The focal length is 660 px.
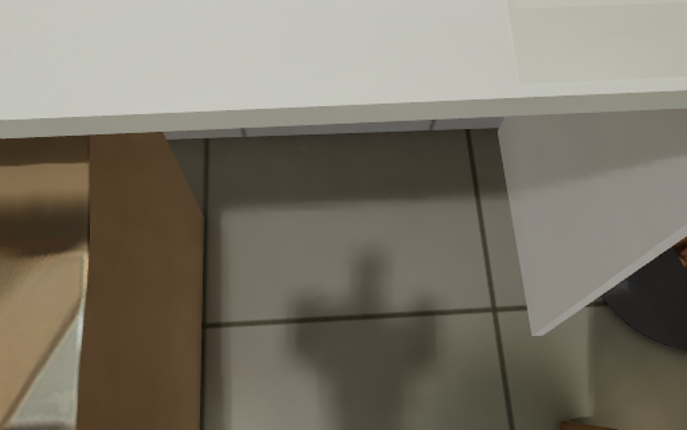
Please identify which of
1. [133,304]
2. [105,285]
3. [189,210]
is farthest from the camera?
[189,210]

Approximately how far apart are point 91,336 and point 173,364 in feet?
1.01

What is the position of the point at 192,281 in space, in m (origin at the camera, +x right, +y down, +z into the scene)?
(-0.229, 0.101, 1.001)

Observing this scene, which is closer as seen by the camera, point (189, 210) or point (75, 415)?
point (75, 415)

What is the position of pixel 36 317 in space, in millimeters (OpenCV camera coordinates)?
(-185, 62, 398)

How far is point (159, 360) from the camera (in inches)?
30.51

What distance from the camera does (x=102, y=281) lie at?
589mm

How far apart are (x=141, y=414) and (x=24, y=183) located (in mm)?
347

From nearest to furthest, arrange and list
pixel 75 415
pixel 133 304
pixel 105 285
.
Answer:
pixel 75 415 < pixel 105 285 < pixel 133 304

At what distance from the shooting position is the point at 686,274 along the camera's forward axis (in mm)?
1092

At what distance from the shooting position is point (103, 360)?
0.58 meters

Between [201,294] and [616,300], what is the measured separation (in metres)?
0.68

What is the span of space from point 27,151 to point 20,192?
0.100 feet

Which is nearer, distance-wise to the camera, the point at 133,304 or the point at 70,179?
the point at 70,179

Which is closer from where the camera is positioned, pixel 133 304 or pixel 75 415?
pixel 75 415

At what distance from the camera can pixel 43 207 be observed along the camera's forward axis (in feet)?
1.39

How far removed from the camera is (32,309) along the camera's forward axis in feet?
1.31

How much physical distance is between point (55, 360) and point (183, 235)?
0.57 m

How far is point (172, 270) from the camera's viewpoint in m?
0.87

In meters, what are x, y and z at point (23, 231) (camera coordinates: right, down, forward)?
(-0.203, 0.011, 0.419)

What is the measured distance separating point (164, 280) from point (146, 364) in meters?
0.13

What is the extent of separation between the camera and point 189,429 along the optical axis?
0.93 meters

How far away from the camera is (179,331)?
891 mm
